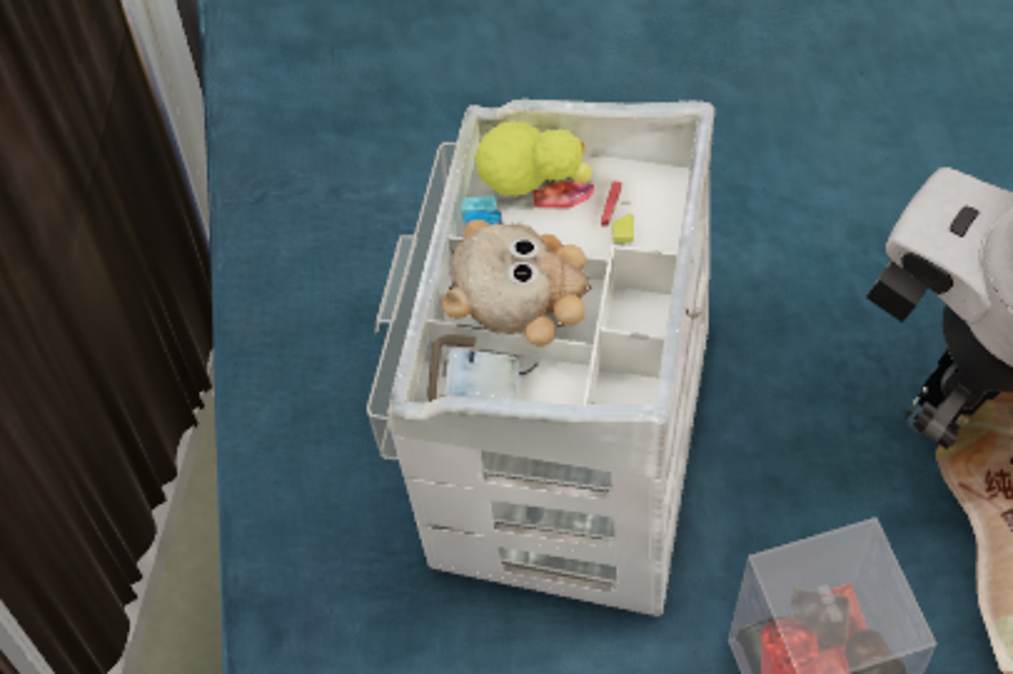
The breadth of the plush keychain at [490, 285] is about 7.5cm.
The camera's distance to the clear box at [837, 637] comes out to 107.1cm.
